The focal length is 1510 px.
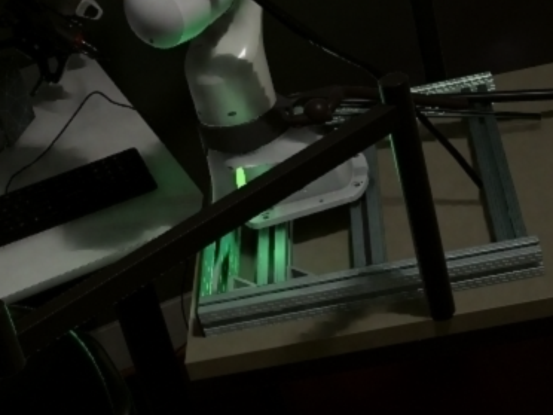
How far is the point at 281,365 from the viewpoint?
1.980m

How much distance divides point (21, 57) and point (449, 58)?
915 millimetres

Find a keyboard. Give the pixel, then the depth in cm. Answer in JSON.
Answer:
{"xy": [119, 177], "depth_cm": 236.6}

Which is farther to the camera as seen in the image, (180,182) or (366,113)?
(180,182)

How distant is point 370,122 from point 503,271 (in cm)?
32.0

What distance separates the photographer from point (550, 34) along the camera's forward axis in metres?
3.277

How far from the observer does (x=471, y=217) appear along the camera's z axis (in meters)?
2.052

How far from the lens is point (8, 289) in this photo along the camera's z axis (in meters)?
2.174

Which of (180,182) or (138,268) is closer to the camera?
(138,268)

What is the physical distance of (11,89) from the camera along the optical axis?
8.478 feet

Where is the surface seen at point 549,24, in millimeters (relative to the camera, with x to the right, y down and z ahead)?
(578, -389, 3265)

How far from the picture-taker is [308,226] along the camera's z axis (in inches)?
83.86

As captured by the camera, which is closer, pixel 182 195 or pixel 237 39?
pixel 237 39

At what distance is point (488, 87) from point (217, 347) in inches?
25.20

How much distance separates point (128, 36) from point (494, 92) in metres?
0.955

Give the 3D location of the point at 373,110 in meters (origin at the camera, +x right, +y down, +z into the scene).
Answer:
(0.110, -0.109, 1.726)

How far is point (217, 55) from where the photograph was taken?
6.557 feet

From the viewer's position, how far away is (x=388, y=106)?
1.727m
